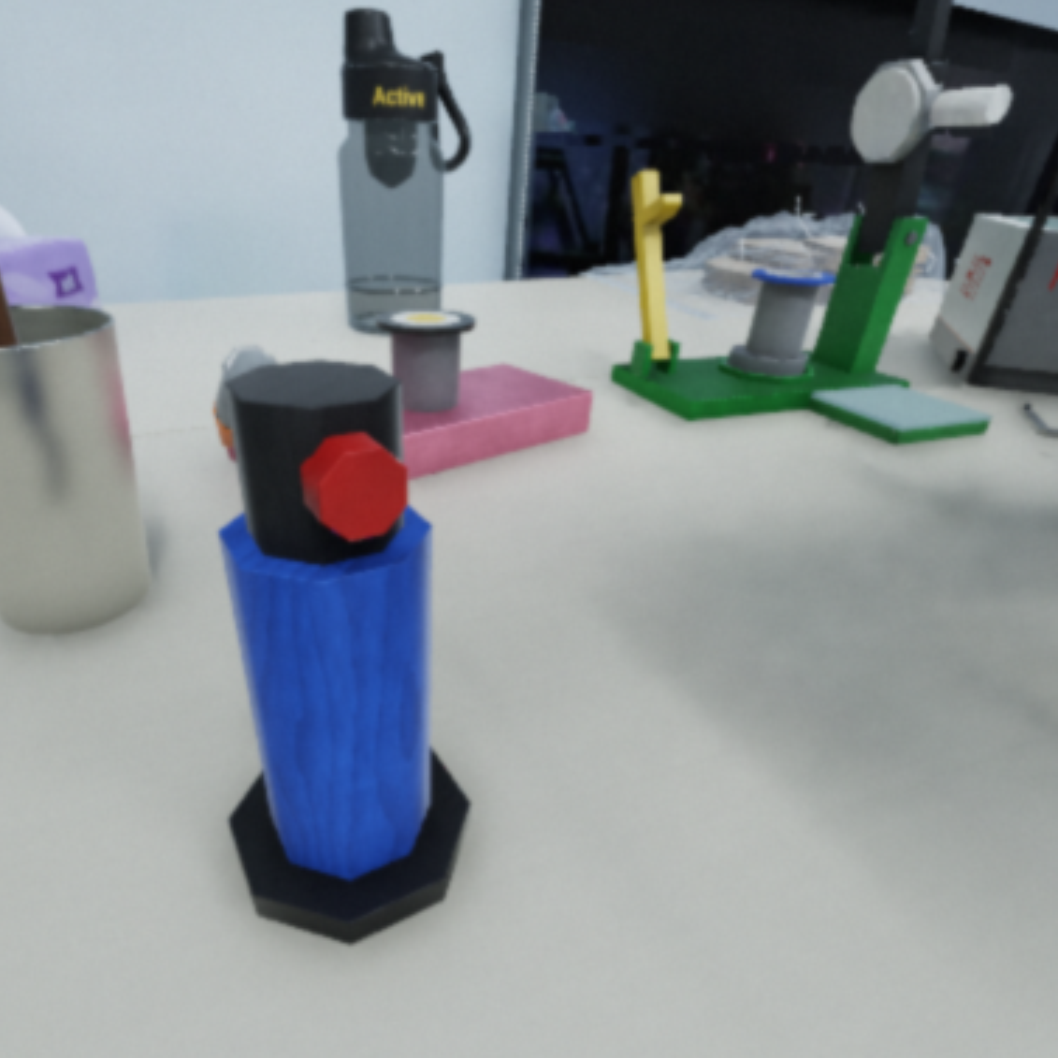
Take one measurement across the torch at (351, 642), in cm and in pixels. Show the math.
Actual span ≈ 3.1 cm
Opposite edges: (238, 647), (431, 640)
Span in the image = √((431 − 238)² + (647 − 640)²) = 193 px
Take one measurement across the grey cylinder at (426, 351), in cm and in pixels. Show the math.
Actual span ≈ 4.7 cm
Opposite edges: (426, 309), (426, 411)
Span in the image = 411 − 309 = 102 px
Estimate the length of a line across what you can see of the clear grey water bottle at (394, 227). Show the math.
Actual span ≈ 7.7 cm
Opposite edges: (343, 227), (443, 227)
Span in the image = 443 − 343 = 100 px
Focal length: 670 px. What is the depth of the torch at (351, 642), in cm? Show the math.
Distance from the camera = focal length × actual span / span in the image = 670 × 3.1 / 193 = 10.8 cm
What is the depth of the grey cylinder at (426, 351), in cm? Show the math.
Distance from the camera = focal length × actual span / span in the image = 670 × 4.7 / 102 = 30.9 cm
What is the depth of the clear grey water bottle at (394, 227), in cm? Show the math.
Distance from the camera = focal length × actual span / span in the image = 670 × 7.7 / 100 = 51.6 cm
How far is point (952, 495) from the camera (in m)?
0.299
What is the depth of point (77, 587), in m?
0.191
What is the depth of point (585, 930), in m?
0.126
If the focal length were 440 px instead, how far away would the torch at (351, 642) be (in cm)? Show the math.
Distance from the camera = focal length × actual span / span in the image = 440 × 3.1 / 193 = 7.1 cm
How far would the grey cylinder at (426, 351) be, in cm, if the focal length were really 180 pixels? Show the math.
Distance from the camera = focal length × actual span / span in the image = 180 × 4.7 / 102 = 8.3 cm
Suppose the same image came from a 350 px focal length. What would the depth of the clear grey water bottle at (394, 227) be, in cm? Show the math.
Distance from the camera = focal length × actual span / span in the image = 350 × 7.7 / 100 = 26.9 cm
